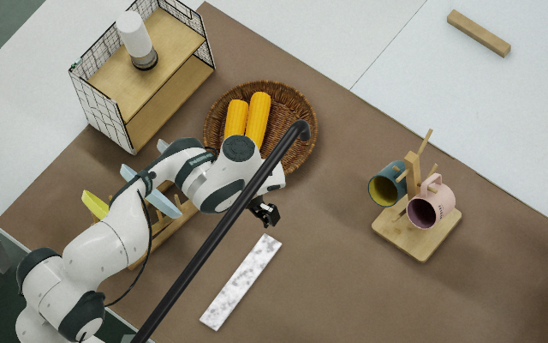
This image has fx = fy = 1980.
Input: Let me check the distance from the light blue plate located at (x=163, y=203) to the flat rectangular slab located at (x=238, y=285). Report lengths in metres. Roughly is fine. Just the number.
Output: 0.3
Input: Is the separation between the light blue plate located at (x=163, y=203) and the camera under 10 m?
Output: yes
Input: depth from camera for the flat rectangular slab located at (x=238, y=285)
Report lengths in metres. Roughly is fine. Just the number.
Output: 4.7
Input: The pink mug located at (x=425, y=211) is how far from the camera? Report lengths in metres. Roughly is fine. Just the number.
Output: 4.6
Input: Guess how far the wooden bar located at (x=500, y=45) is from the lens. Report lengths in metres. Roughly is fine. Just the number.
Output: 4.9
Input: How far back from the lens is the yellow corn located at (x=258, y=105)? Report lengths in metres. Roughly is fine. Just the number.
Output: 4.8
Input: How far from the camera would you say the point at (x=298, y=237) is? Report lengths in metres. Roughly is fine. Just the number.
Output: 4.7
